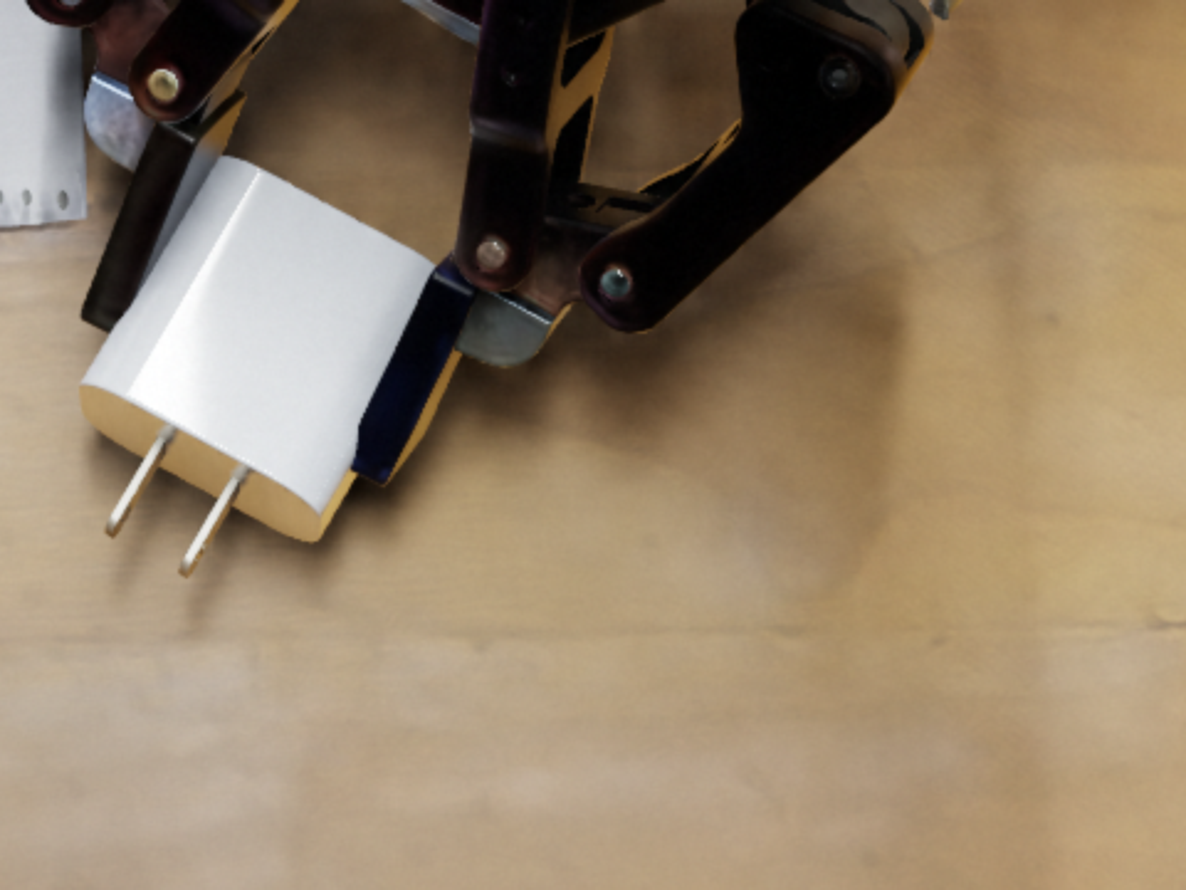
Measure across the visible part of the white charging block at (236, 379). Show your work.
Actual size ≈ 4.0 cm
Edges: (121, 317), (355, 443)
Apparent size = √((355 − 121)² + (443 − 317)²) = 266 px
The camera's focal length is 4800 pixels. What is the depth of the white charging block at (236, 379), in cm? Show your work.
Depth = focal length × actual size ÷ apparent size = 4800 × 4.0 ÷ 266 = 72.2 cm
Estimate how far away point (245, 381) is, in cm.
71.2
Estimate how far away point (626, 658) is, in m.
0.735
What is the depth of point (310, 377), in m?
0.713
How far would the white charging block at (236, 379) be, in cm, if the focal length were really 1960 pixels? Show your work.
Depth = focal length × actual size ÷ apparent size = 1960 × 4.0 ÷ 266 = 29.5 cm
